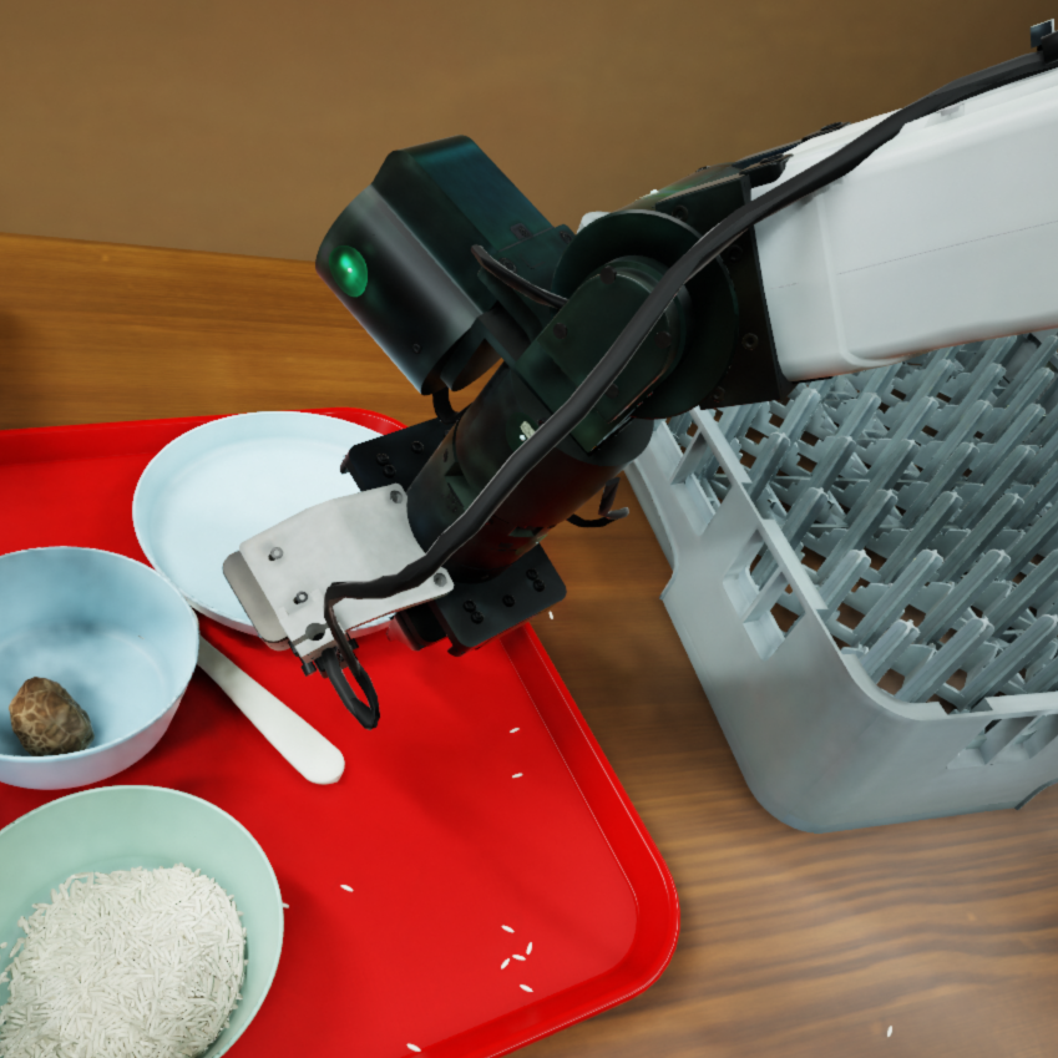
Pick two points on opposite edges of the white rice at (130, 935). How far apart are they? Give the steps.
Actual span ≈ 2.8 cm
Endpoints: (93, 931), (166, 939)
Span in pixels = √((166 − 93)² + (939 − 931)²) = 73 px
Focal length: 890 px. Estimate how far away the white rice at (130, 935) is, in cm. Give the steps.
Depth = focal length × actual span ÷ span in pixels = 890 × 2.8 ÷ 73 = 34.1 cm
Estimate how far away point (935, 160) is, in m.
0.20
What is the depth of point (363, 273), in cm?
30.1
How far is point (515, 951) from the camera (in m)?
0.40
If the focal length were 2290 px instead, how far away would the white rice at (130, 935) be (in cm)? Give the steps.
Depth = focal length × actual span ÷ span in pixels = 2290 × 2.8 ÷ 73 = 87.8 cm
